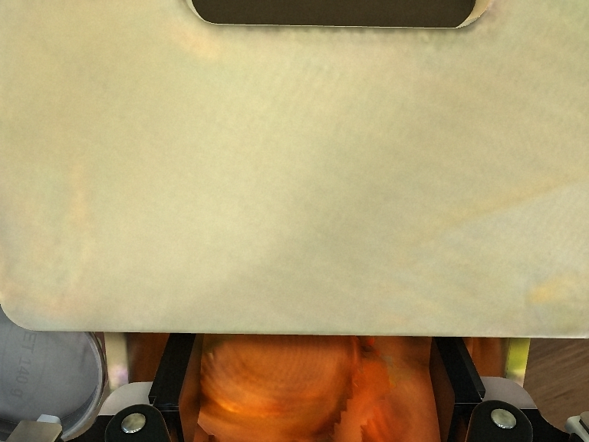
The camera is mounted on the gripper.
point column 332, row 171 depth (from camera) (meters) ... 0.10
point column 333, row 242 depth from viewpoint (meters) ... 0.11
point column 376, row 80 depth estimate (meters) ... 0.10
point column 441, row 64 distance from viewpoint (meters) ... 0.10
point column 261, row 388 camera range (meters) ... 0.13
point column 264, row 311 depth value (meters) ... 0.11
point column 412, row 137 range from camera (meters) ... 0.10
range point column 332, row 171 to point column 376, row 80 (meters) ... 0.02
